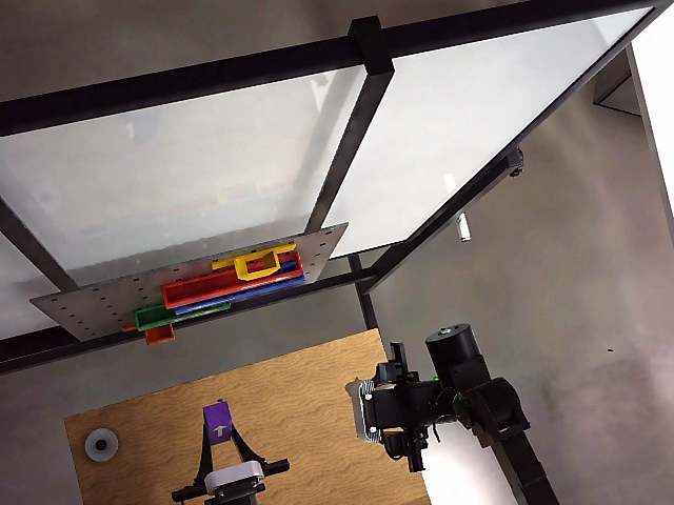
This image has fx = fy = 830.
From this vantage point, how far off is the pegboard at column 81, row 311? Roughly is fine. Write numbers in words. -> One hundred thirteen centimetres.
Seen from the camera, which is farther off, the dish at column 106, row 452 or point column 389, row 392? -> The dish at column 106, row 452.
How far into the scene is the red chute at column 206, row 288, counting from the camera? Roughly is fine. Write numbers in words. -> One hundred thirteen centimetres.
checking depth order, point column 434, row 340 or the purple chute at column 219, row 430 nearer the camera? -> Point column 434, row 340.
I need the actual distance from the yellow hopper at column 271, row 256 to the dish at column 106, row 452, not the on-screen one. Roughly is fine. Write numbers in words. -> Fifty centimetres.
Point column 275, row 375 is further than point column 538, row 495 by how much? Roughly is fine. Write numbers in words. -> Forty-six centimetres.
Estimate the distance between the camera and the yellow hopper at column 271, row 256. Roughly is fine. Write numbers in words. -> One hundred seven centimetres.
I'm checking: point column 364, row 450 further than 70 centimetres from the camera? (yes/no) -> Yes.
